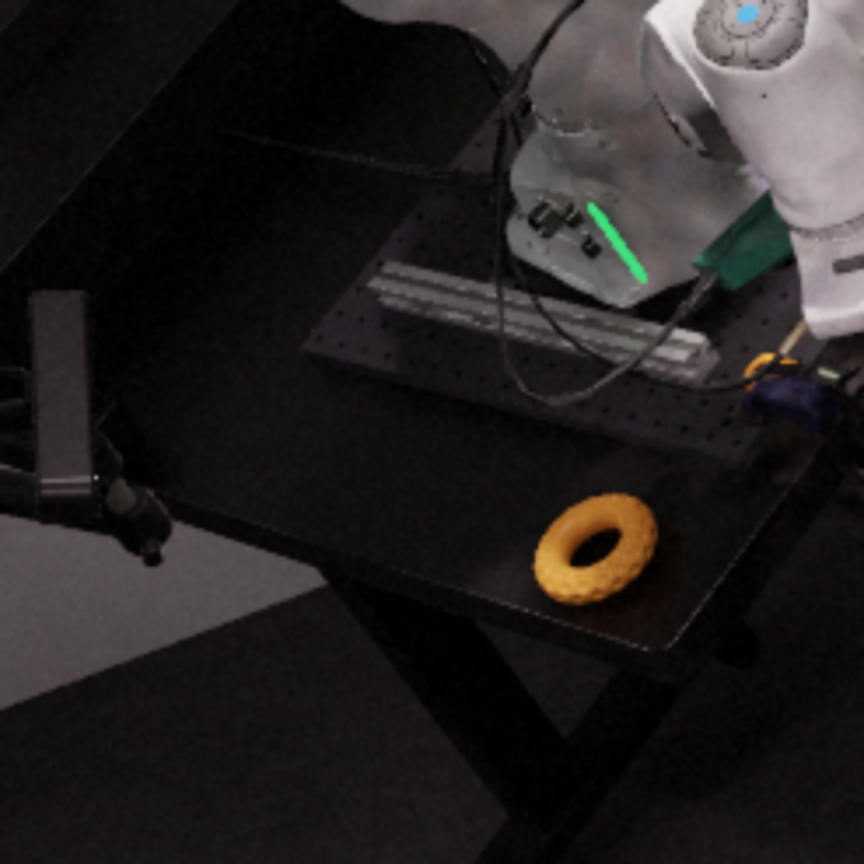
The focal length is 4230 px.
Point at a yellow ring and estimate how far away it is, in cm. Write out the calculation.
Pixel: (610, 571)
Endpoints: (539, 577), (654, 520)
Apparent size = sqrt((654 - 539)^2 + (577 - 520)^2) = 128 px
True size: about 8.6 cm
Distance = focal length * true size / apparent size = 4230 * 8.6 / 128 = 284.2 cm
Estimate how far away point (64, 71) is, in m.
3.399
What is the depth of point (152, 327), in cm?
327.6
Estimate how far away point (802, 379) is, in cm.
283.3
